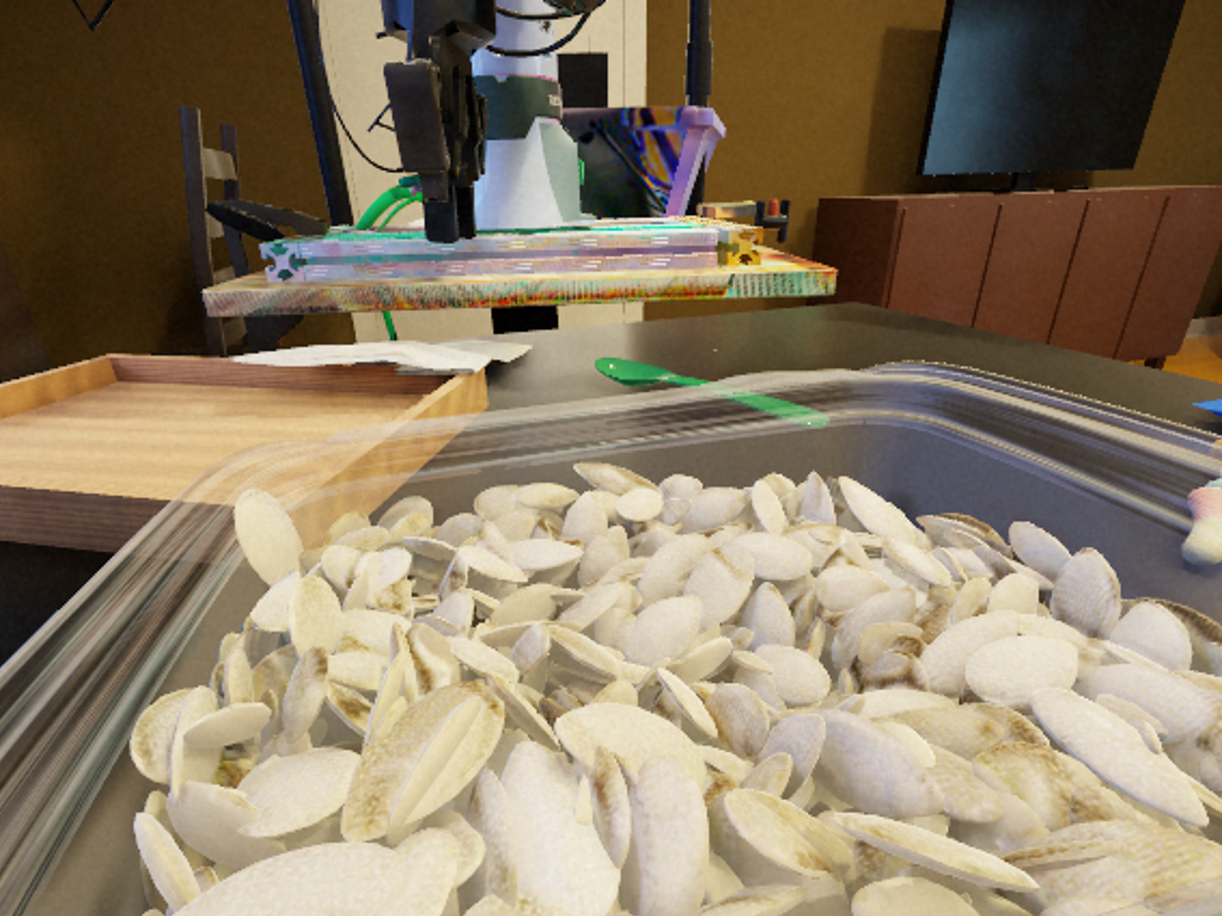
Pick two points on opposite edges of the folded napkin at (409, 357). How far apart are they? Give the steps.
True size ~ 16.7 cm
Endpoints: (228, 357), (512, 357)
Apparent size = 512 - 228 = 284 px
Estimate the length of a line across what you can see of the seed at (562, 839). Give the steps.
True size ~ 2.0 cm
Endpoints: (546, 748), (576, 915)
Apparent size = sqrt((576 - 546)**2 + (915 - 748)**2) = 170 px
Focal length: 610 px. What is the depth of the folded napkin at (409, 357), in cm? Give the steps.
Depth = focal length * true size / apparent size = 610 * 16.7 / 284 = 35.9 cm
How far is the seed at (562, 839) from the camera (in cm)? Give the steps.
Depth = focal length * true size / apparent size = 610 * 2.0 / 170 = 7.2 cm
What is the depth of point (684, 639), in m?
0.118
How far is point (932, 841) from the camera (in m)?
0.062
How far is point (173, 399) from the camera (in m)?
0.373
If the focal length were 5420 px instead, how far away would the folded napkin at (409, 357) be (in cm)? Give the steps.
Depth = focal length * true size / apparent size = 5420 * 16.7 / 284 = 318.7 cm
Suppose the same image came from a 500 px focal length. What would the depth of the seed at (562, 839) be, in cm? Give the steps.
Depth = focal length * true size / apparent size = 500 * 2.0 / 170 = 5.9 cm
